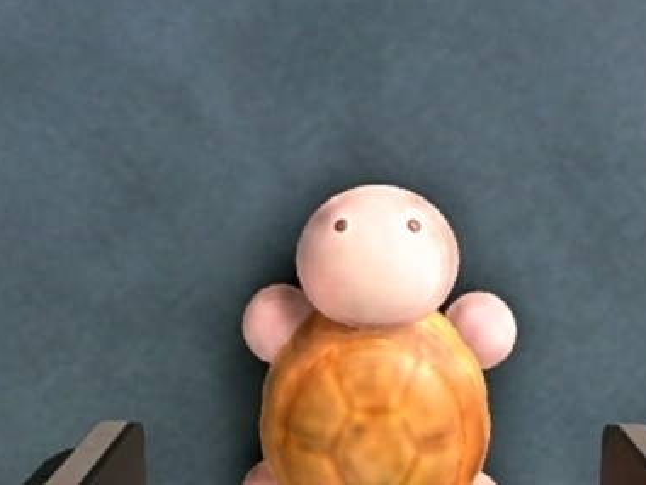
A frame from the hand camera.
Determine whether the toy turtle at (383,405) is located at a distance greater than 7 centimetres from the camera. True or false?
true
is pixel (80,181) further away than 10 centimetres from cam
True or false?
true
What distance is there between the toy turtle at (383,405) and pixel (500,254)? I need it in centimetres. Roughly is fine. Write numbers in words.
five centimetres
i need the depth for pixel (638,82)
I need it in centimetres. Roughly is fine. Write numbers in words.
sixteen centimetres
How much distance separates the camera from pixel (189,135)? I need it in centimetres. Roughly is fine. Write numbers in words.
seventeen centimetres
